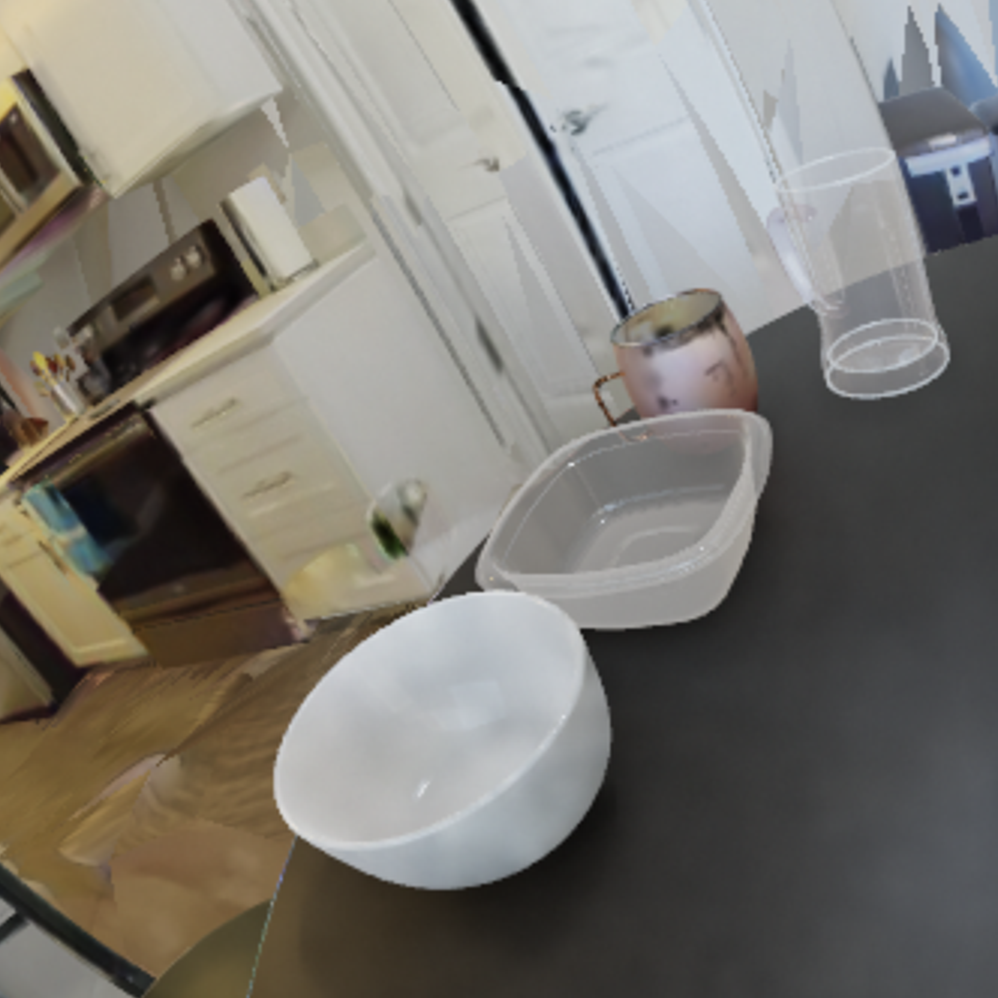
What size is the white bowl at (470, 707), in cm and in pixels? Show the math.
Real size ≈ 14.7 cm
Opposite edges: (292, 828), (598, 675)
Size in the image = √((598 - 292)² + (828 - 675)²) = 342 px
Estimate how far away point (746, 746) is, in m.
0.342
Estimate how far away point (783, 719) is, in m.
0.342
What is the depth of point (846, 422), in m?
0.493
